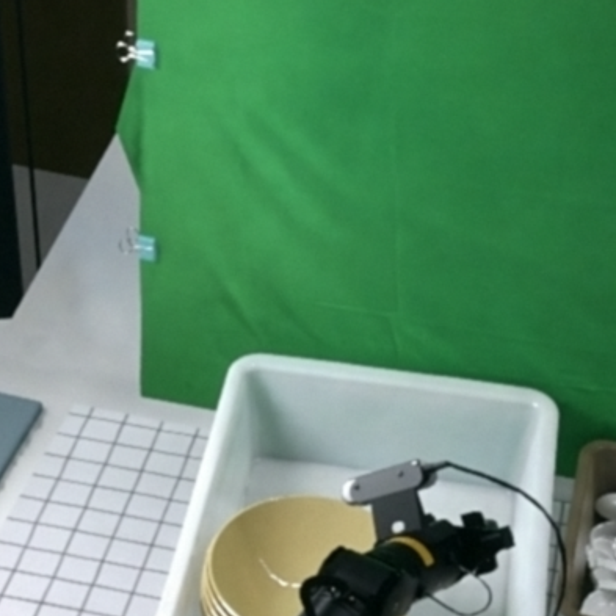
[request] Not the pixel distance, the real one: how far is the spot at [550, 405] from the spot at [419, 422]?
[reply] Approximately 0.16 metres.
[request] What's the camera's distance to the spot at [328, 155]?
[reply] Approximately 1.91 metres.
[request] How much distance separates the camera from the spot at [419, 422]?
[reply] Approximately 2.04 metres.
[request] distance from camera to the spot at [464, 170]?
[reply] Approximately 1.88 metres.
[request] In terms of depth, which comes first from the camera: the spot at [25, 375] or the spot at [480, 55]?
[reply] The spot at [480, 55].
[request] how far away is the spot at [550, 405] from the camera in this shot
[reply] Approximately 2.00 metres.
